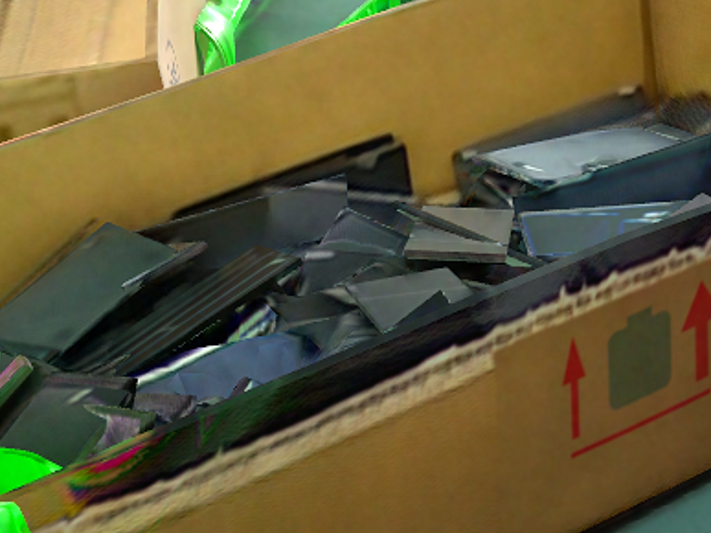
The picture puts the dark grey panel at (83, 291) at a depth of 77.2cm.
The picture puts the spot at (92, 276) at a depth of 77.7cm.
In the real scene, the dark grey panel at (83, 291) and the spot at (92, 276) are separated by 0.7cm, point to point.
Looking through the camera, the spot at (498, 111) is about 89.7cm away.
